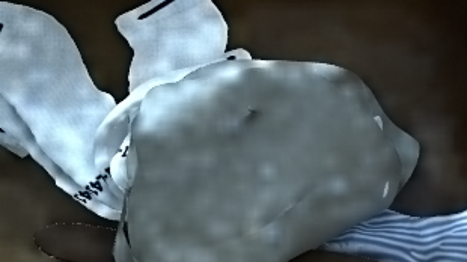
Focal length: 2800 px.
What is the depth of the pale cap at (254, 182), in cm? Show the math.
Physical size ≈ 16.6 cm
Edges: (190, 72), (297, 255)
Size in the image = √((297 - 190)² + (255 - 72)²) = 212 px
Depth = focal length · physical size / size in the image = 2800 · 16.6 / 212 = 219.2 cm
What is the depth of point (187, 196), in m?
2.111
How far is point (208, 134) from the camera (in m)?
2.107
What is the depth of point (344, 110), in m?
2.141
